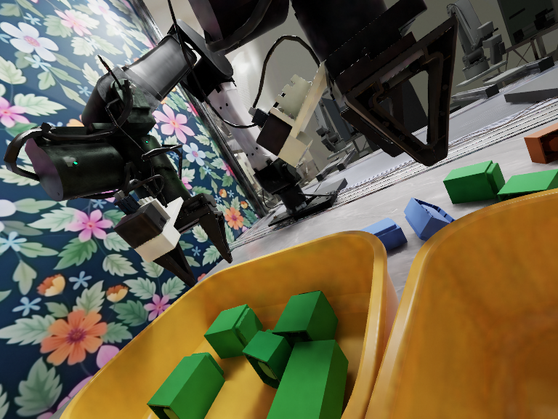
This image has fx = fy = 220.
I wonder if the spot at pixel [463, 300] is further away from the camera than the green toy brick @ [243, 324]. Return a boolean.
False
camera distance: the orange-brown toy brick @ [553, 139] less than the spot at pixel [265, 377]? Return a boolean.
False
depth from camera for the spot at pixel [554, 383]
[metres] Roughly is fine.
About 0.09 m
